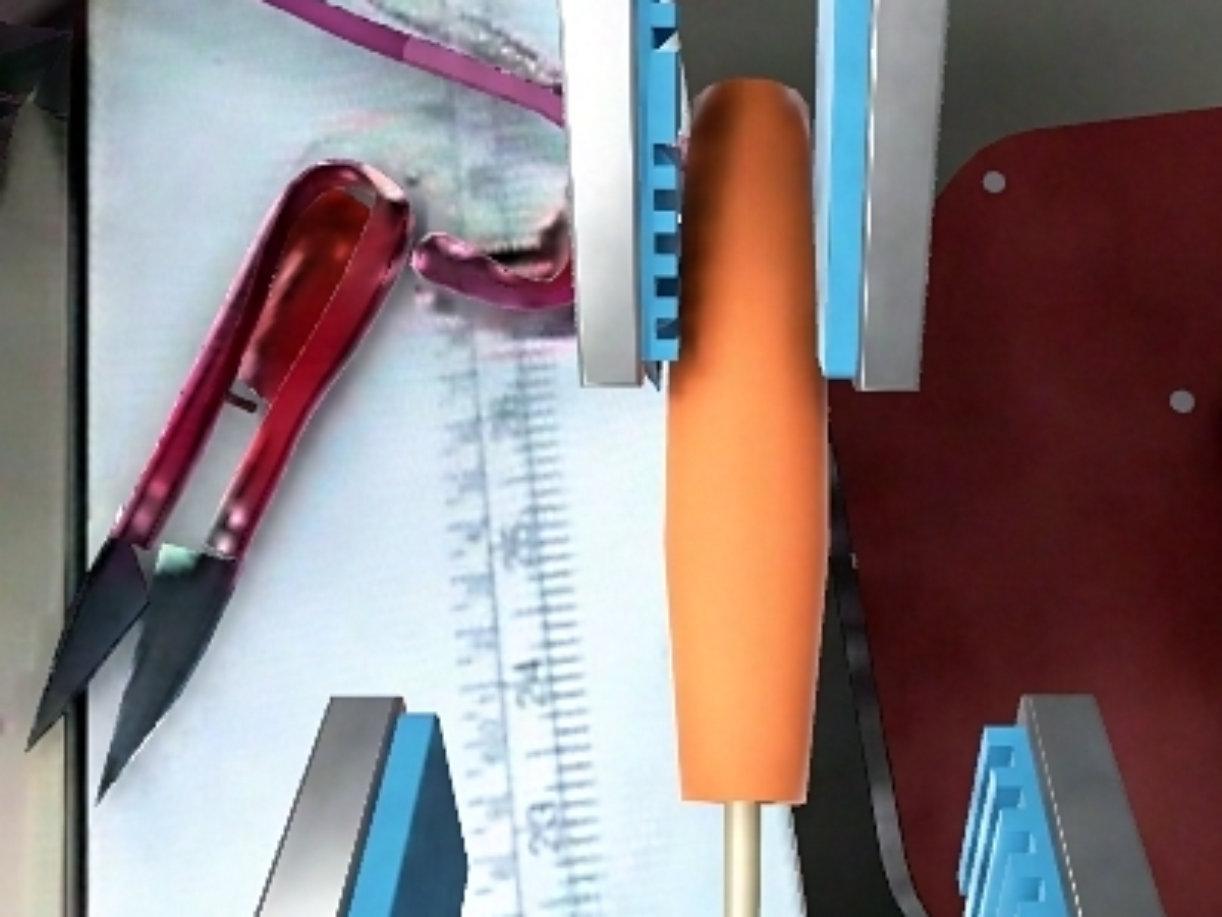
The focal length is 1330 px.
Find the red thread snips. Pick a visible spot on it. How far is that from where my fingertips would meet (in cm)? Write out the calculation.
Where the fingertips would meet: at (713, 792), depth ≈ 11.4 cm
Red thread snips: at (362, 249), depth ≈ 25.5 cm
Forward = object depth − fingertip depth = 25.5 − 11.4 = 14.1 cm
Right of the fingertips ≈ -6.9 cm
Down from the fingertips ≈ -7.0 cm
Straight-line distance = √(forward² + right² + down²) = √(14.1² + (-6.9)² + (-7.0)²) = 17.2 cm
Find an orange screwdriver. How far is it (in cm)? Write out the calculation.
Location: (740, 405)
Edges: (675, 707), (814, 707)
Apparent span = 814 − 675 = 139 px
True span ≈ 1.3 cm
Distance = focal length × true span ÷ apparent span = 1330 × 1.3 ÷ 139 = 12.4 cm
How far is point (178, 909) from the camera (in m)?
0.23
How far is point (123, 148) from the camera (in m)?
0.27
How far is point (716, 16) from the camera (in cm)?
112.1
